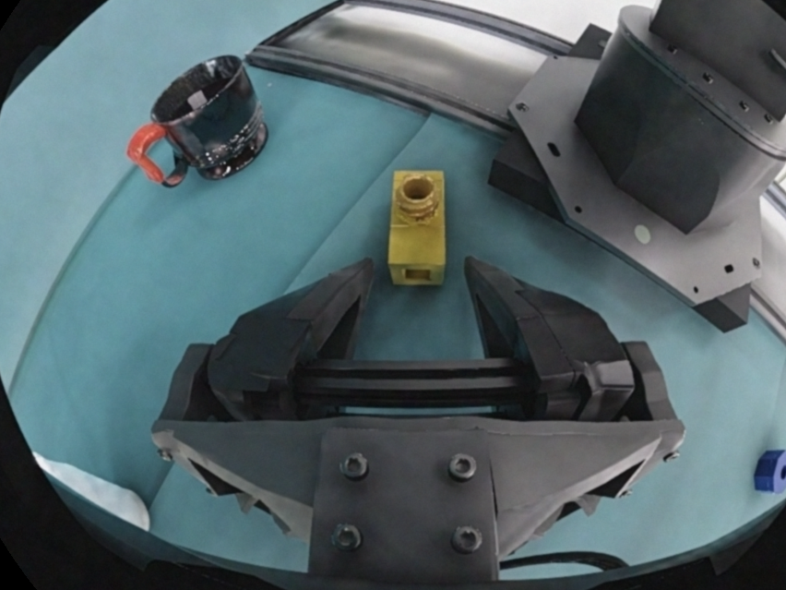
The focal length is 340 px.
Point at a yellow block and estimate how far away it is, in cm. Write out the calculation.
Position in the image: (410, 249)
Opposite edges: (416, 171), (416, 284)
Apparent size = 284 − 171 = 113 px
Real size ≈ 5.6 cm
Distance from the camera = focal length × real size / apparent size = 340 × 5.6 / 113 = 16.8 cm
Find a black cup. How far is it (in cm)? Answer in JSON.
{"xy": [222, 129], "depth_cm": 17.3}
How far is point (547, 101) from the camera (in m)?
0.182
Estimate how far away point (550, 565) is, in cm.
11.9
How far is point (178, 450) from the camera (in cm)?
6.7
